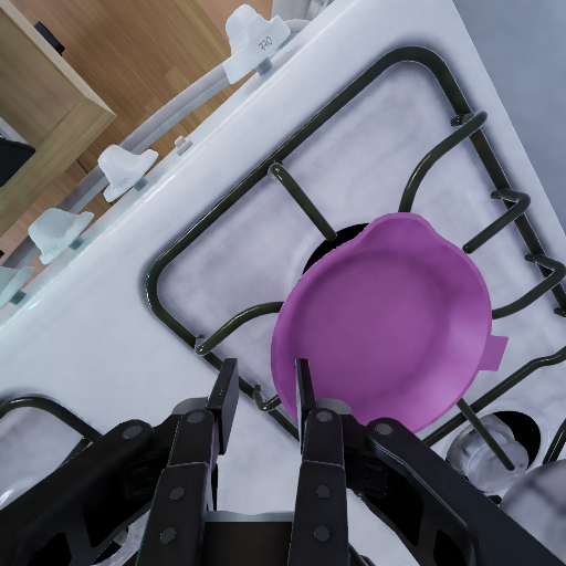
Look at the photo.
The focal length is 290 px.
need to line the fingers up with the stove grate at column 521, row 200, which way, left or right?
Easy: right.
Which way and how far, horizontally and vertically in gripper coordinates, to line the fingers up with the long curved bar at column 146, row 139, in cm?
It's 13.4 cm left and 14.8 cm up.
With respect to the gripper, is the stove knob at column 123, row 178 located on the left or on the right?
The stove knob at column 123, row 178? left.
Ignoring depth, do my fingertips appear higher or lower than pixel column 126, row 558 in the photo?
In the photo, the fingertips appear higher than pixel column 126, row 558.
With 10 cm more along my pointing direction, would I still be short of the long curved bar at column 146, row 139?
yes
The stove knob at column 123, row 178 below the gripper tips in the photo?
No.
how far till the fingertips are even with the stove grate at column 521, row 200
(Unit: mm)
About 51 mm, forward only.
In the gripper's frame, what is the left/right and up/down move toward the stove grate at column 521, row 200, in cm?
It's 14.9 cm right and 8.5 cm up.
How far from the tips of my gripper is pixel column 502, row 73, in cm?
Close to 32.2 cm.
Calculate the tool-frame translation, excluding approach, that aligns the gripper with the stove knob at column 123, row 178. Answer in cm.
You'd move 10.4 cm left and 10.0 cm up.
